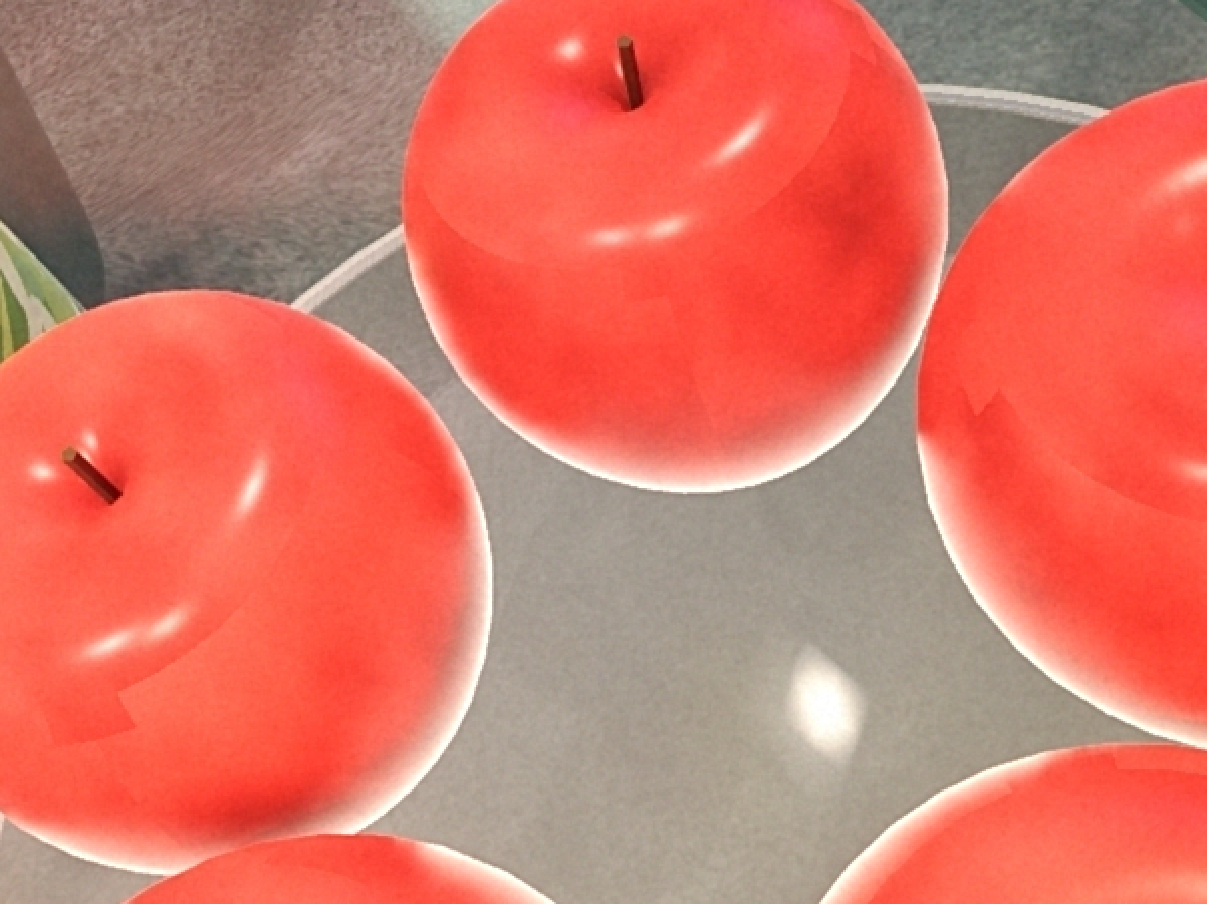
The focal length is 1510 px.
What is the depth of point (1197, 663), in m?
0.14
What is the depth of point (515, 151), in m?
0.17
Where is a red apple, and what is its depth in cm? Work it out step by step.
Position in the image: (774, 183)
Edges: (436, 337), (921, 94)
Size in pixels = √((921 − 436)² + (337 − 94)²) = 542 px
Physical size ≈ 6.4 cm
Depth = focal length × physical size / size in pixels = 1510 × 6.4 / 542 = 17.8 cm
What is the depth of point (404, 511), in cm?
16.6
